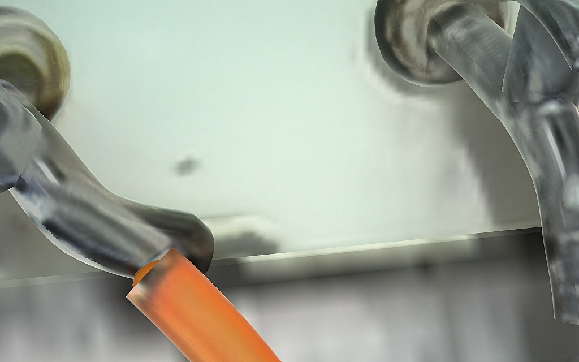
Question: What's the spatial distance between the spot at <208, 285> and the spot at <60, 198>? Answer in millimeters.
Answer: about 49 mm

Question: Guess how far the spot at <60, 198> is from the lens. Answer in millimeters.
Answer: about 566 mm

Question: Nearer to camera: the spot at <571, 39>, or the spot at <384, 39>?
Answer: the spot at <571, 39>

